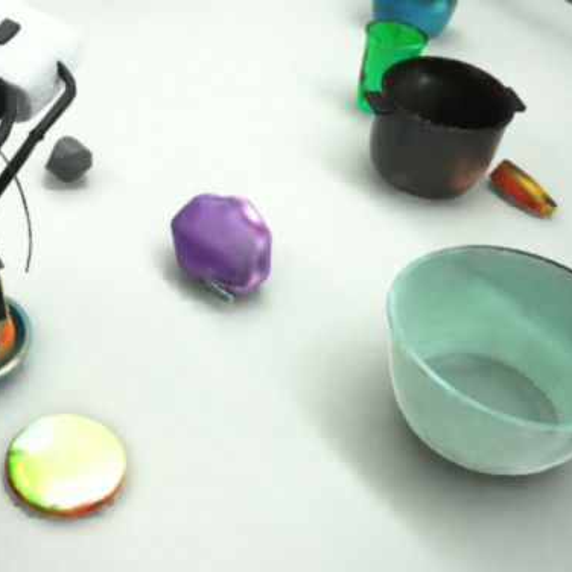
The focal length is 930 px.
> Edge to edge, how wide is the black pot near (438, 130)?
115 mm
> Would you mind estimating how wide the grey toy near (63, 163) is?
32 mm
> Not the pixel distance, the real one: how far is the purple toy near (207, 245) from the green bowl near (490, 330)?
208 mm
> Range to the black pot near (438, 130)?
758 mm
